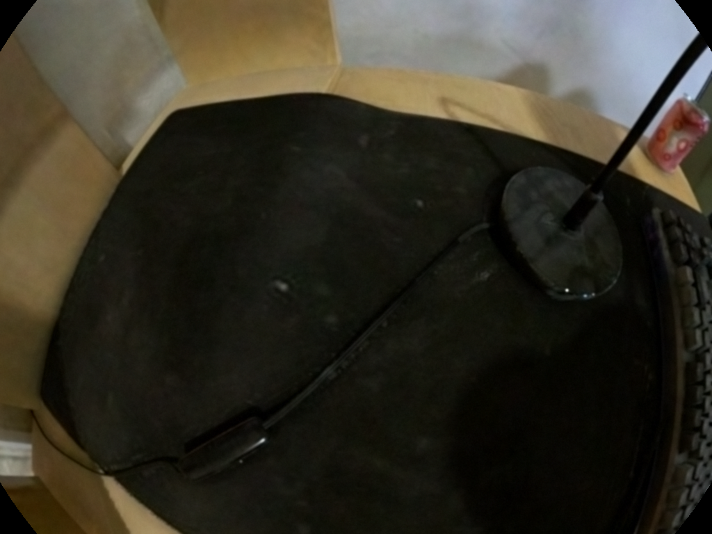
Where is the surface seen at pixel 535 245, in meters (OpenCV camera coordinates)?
(0.121, -0.014, 0.167)

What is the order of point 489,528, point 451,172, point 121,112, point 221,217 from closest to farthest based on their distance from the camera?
point 489,528
point 221,217
point 451,172
point 121,112

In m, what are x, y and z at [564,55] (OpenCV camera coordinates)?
(0.497, -0.503, 0.421)

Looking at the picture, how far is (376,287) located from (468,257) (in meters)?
0.069

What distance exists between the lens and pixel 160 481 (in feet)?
0.396

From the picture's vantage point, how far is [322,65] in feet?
0.988

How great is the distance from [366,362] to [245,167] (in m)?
0.182

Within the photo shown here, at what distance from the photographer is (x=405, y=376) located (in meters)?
0.163

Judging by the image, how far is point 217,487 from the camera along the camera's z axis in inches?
4.87

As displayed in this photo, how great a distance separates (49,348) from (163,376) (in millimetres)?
197

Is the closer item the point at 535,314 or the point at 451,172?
the point at 535,314

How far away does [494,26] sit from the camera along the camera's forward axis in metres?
0.426

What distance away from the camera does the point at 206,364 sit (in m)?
0.155

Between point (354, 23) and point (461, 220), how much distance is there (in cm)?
61.1

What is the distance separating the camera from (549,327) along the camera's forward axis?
165 mm

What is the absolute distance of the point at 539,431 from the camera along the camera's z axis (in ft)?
0.449

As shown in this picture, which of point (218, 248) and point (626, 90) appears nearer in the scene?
point (218, 248)

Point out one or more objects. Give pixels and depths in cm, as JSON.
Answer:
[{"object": "pink soda can", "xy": [656, 147], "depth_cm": 21.1}, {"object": "black inline cable module", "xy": [249, 437], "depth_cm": 13.0}, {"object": "black lamp", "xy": [567, 219], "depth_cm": 16.8}]
